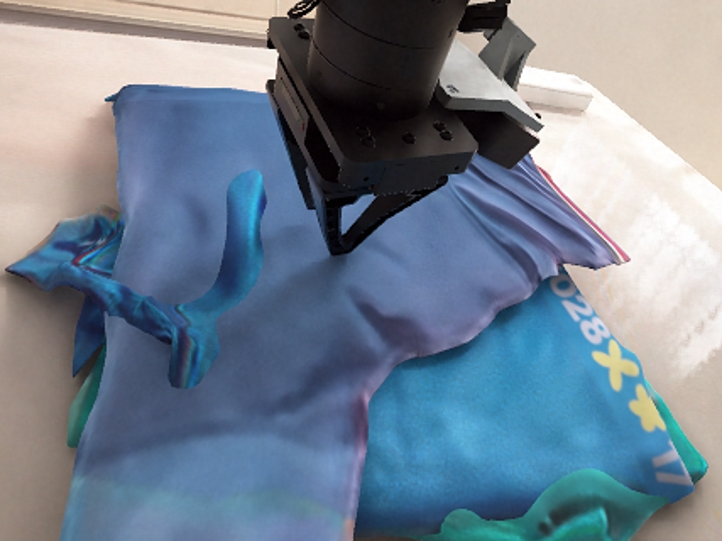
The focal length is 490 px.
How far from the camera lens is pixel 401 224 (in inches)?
12.69

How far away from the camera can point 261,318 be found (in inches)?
9.63

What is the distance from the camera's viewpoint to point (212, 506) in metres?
0.18

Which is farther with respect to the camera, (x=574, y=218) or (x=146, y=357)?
(x=574, y=218)

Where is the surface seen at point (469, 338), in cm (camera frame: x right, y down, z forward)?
(6.0, 3.8, 26.5)

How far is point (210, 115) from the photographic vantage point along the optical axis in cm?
38.0

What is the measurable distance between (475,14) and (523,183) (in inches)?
8.62

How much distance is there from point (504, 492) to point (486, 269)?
0.430ft

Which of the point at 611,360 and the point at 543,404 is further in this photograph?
the point at 611,360

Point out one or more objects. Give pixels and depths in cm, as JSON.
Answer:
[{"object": "white rounded box", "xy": [580, 95], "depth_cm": 61.6}]

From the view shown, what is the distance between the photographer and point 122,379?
212 millimetres

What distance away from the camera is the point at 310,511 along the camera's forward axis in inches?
7.13

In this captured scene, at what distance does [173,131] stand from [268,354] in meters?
0.21

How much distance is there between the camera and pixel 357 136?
194 millimetres

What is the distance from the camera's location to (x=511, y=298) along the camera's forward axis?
29.2 cm

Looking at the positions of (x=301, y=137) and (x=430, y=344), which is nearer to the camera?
(x=301, y=137)

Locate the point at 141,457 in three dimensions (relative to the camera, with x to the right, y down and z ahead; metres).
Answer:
(-0.082, 0.070, 0.187)

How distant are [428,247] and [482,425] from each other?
4.60 inches
